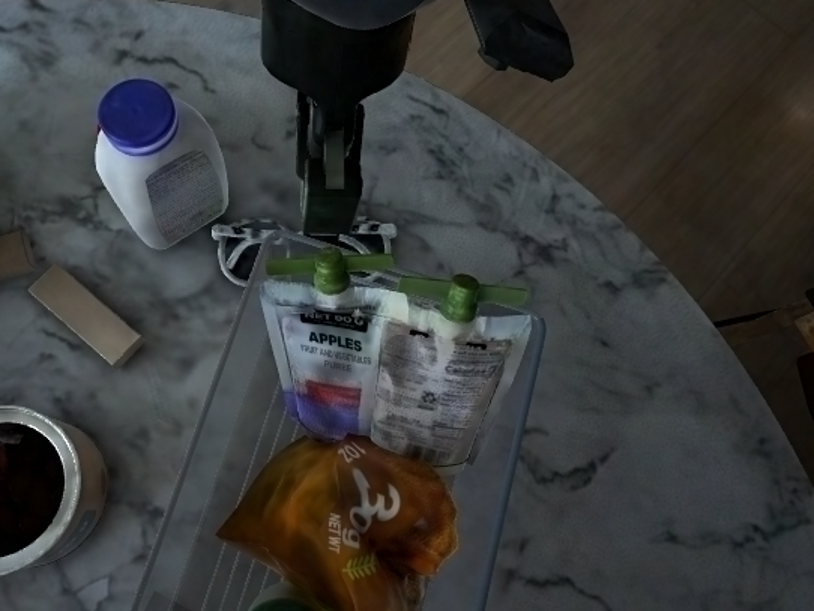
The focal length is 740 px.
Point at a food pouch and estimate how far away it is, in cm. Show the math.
Location: (452, 397)
Opposite edges: (378, 356), (502, 402)
Span in the image = √((502 - 378)² + (402 - 356)²) = 132 px
Real span ≈ 7.4 cm
Distance from the camera = focal length · real span / span in the image = 740 · 7.4 / 132 = 41.5 cm
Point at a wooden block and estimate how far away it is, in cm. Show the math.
Location: (99, 332)
Opposite edges: (42, 275), (132, 355)
Span in the image = √((132 - 42)² + (355 - 275)²) = 120 px
Real span ≈ 7.7 cm
Distance from the camera = focal length · real span / span in the image = 740 · 7.7 / 120 = 47.5 cm
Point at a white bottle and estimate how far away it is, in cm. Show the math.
Location: (146, 195)
Opposite edges: (112, 199), (219, 146)
Span in the image = √((219 - 112)² + (199 - 146)²) = 119 px
Real span ≈ 6.7 cm
Distance from the camera = focal length · real span / span in the image = 740 · 6.7 / 119 = 41.7 cm
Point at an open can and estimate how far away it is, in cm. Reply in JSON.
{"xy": [38, 508], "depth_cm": 42.4}
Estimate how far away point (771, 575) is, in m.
0.459
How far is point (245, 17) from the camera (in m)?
0.566
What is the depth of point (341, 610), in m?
0.358
